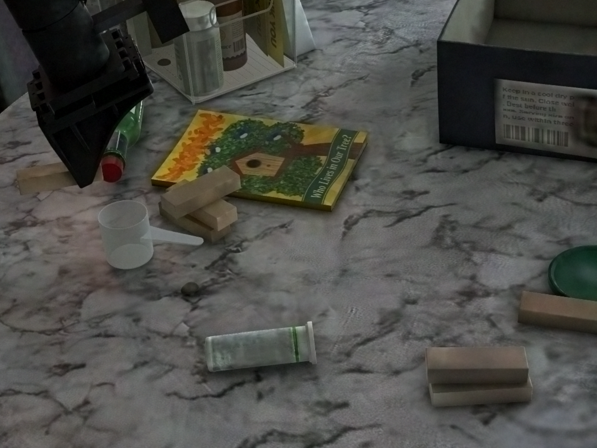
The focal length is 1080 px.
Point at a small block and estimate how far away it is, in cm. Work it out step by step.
Pixel: (555, 311)
Edges: (556, 328), (561, 296)
Size in pixels = sqrt((561 - 556)^2 + (328 - 296)^2) = 32 px
True size: about 2.8 cm
Depth = focal length * true size / size in pixels = 1080 * 2.8 / 32 = 94.5 cm
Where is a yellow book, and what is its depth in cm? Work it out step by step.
Pixel: (320, 160)
Edges: (175, 146), (352, 172)
Size in pixels = sqrt((352 - 175)^2 + (172 - 146)^2) = 179 px
True size: about 19.3 cm
Depth = focal length * true size / size in pixels = 1080 * 19.3 / 179 = 116.4 cm
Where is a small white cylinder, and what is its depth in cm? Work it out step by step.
Pixel: (216, 355)
Edges: (205, 354), (307, 343)
Size in pixels = sqrt((307 - 205)^2 + (354 - 343)^2) = 103 px
True size: about 8.1 cm
Depth = focal length * true size / size in pixels = 1080 * 8.1 / 103 = 84.9 cm
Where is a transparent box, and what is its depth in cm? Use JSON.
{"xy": [273, 32], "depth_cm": 124.1}
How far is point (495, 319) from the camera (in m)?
0.902
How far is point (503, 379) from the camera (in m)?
0.818
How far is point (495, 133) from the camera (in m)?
1.095
